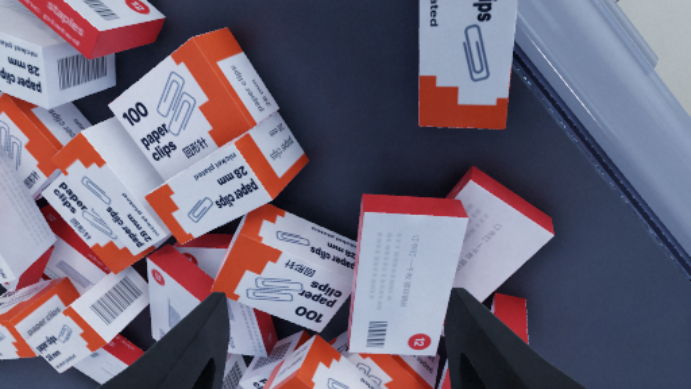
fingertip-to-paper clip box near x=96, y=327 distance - 15.4 centimeters
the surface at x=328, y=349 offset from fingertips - Left: 0.5 centimeters, down: 8.2 centimeters, forward: 5.6 centimeters
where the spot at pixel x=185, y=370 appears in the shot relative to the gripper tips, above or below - Below
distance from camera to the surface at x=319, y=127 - 18.8 centimeters
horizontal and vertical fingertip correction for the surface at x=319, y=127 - Left: 0.8 centimeters, up: 0.8 centimeters
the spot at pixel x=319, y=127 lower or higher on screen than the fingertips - Higher
